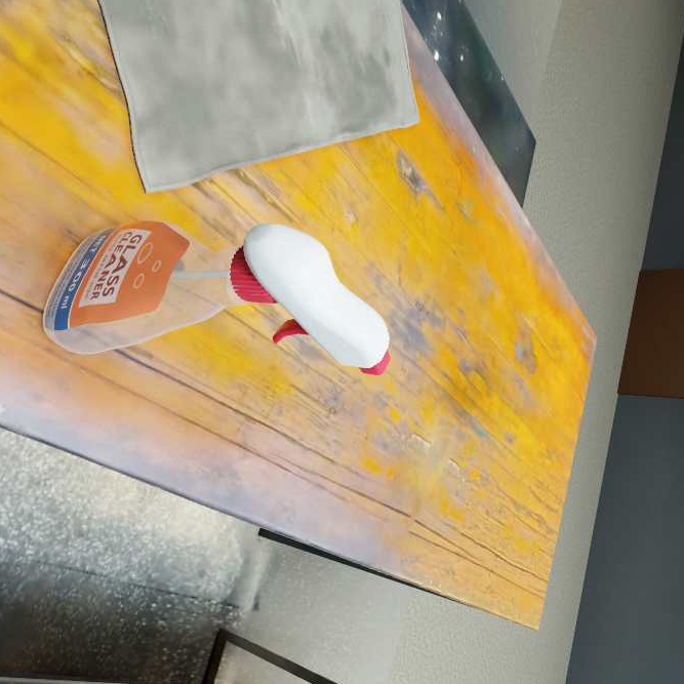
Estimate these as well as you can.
How far away from the viewer does the clear spray bottle @ (x=159, y=297) sit? Measure in inches. A rough figure will do. Number only. Answer: 14
Can you estimate how far the clear spray bottle @ (x=159, y=297) is from point (x=189, y=156)? Measure in inches. A rough figure will do. Number only. Answer: 8
how far is point (x=33, y=118) from the grey cloth @ (x=255, y=90) in real life
Measure in inches. A rough figure will do. Number only. Answer: 8
Which has more distance from the camera: the grey cloth @ (x=255, y=90) or point (x=525, y=287)? Answer: point (x=525, y=287)
how far away is point (x=483, y=109) from the camera in this shot
Measure in inches. A rough figure will do. Number only. Answer: 57
